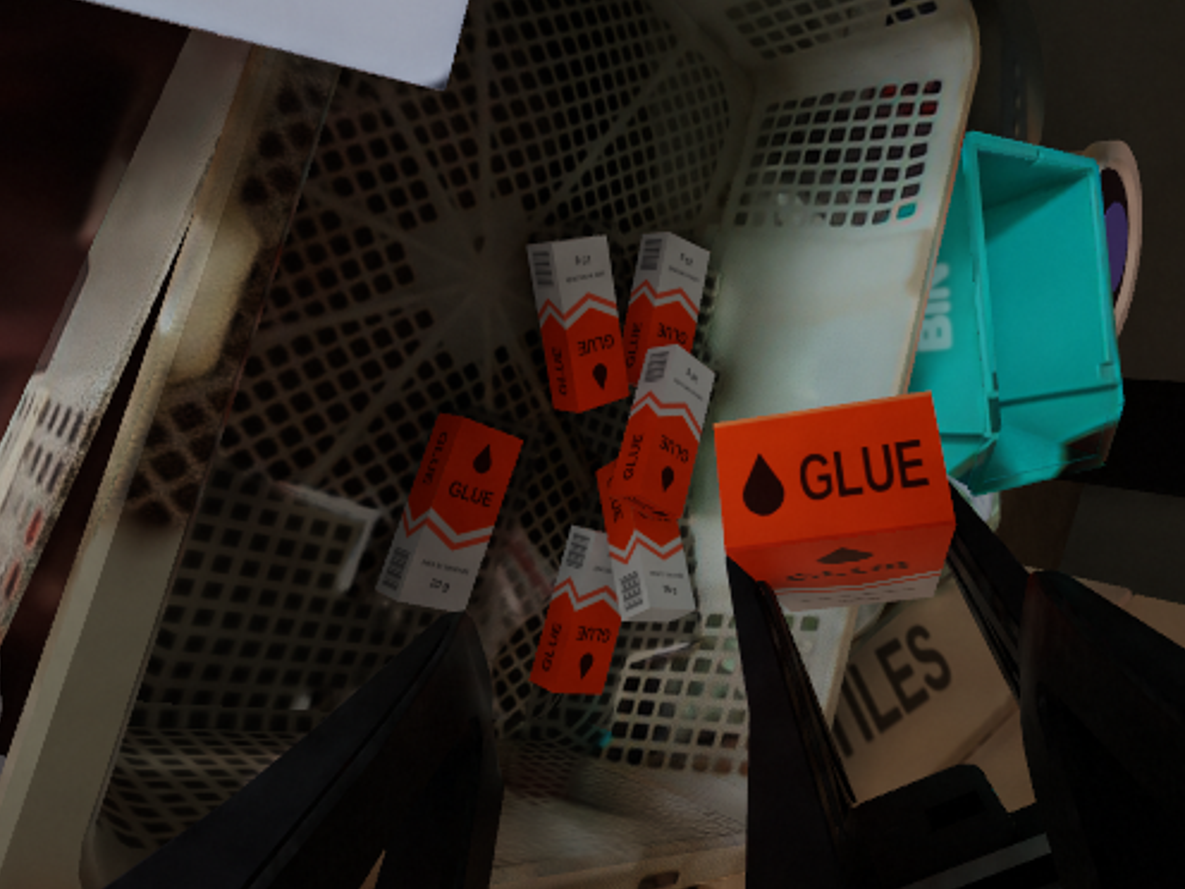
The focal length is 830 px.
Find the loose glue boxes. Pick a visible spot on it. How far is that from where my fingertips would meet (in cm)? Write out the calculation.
Where the fingertips would meet: at (745, 639), depth ≈ 9.8 cm
Loose glue boxes: at (576, 261), depth ≈ 44.3 cm
Ahead = object depth - fingertip depth = 44.3 - 9.8 = 34.5 cm
Right of the fingertips ≈ -7.5 cm
Down from the fingertips ≈ -11.3 cm
Total distance = √(ahead² + right² + down²) = √(34.5² + (-7.5)² + (-11.3)²) = 37.1 cm
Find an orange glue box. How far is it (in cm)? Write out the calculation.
Location: (892, 526)
Edge pixels: (721, 524), (950, 490)
Span in pixels = √((950 - 721)² + (524 - 490)²) = 232 px
Real span ≈ 3.8 cm
Distance = focal length × real span / span in pixels = 830 × 3.8 / 232 = 13.6 cm
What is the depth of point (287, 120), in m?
0.205
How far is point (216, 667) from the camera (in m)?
0.354
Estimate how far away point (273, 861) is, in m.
0.056
